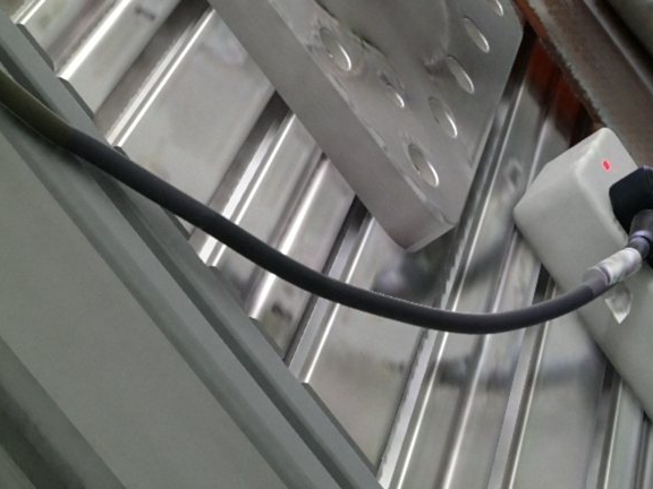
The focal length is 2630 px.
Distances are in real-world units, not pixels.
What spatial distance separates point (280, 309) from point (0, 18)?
0.363ft

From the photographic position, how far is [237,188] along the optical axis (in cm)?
75.2

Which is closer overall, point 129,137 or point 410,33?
point 129,137

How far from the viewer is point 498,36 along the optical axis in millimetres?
954

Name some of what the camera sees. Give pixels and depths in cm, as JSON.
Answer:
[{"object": "black plug", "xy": [647, 216], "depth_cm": 88.8}]

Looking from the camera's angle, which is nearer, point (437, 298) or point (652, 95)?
point (437, 298)

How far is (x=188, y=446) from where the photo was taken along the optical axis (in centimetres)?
65.6

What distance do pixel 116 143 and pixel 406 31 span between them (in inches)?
8.39

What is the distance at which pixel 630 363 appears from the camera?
0.91 metres

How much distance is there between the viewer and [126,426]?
0.66 meters

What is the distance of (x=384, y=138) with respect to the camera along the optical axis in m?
0.79

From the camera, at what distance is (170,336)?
645mm

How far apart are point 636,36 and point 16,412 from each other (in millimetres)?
554

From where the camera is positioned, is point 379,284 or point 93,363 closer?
point 93,363

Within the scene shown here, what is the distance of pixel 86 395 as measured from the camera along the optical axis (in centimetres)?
65.5

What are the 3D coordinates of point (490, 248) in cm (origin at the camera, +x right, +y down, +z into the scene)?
(5.4, 0.1, 87.0)

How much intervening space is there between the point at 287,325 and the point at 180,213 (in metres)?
0.05

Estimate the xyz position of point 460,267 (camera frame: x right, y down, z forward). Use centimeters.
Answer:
(4.3, 0.7, 84.4)
